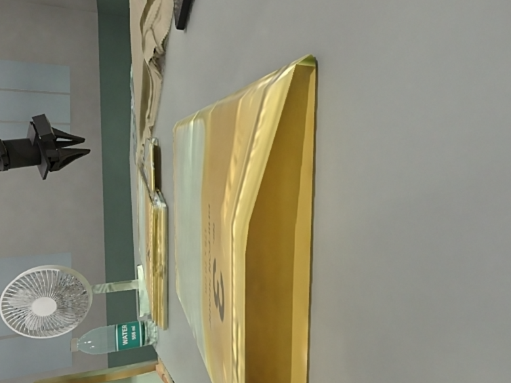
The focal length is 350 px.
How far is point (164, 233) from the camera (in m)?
0.596
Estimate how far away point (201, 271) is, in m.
0.287
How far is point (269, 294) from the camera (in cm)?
18.9
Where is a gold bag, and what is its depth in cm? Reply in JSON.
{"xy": [223, 157], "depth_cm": 21.1}
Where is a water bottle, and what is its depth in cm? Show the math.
Pixel: (143, 335)
Endpoints: (114, 324), (119, 350)
Size in the image = √((119 − 114)² + (350 − 324)²) = 26 px
Physical size ≈ 6.3 cm
Depth = focal length × physical size ÷ size in the image = 350 × 6.3 ÷ 26 = 84.8 cm
